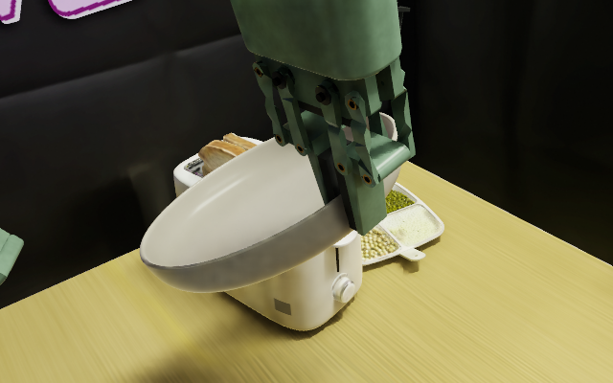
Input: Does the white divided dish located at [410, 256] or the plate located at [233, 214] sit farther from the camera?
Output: the white divided dish
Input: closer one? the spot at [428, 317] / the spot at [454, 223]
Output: the spot at [428, 317]
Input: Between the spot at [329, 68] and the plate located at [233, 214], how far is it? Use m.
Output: about 0.25 m
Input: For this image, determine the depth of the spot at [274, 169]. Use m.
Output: about 0.54 m
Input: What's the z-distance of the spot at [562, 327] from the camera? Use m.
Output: about 0.70 m
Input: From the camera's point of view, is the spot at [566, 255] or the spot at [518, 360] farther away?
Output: the spot at [566, 255]
